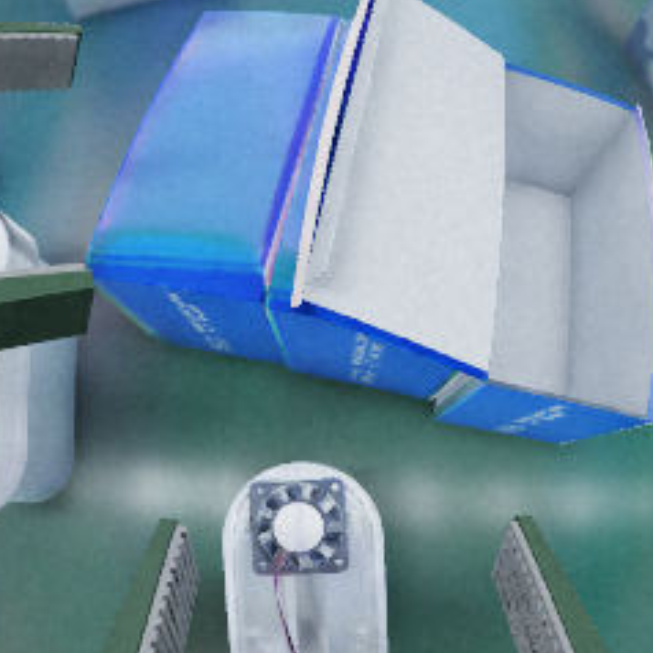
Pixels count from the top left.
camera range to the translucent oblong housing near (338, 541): 18.5cm
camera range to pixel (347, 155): 14.5cm
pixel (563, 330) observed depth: 28.3cm
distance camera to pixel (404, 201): 16.6cm
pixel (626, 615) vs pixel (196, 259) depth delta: 3.8cm
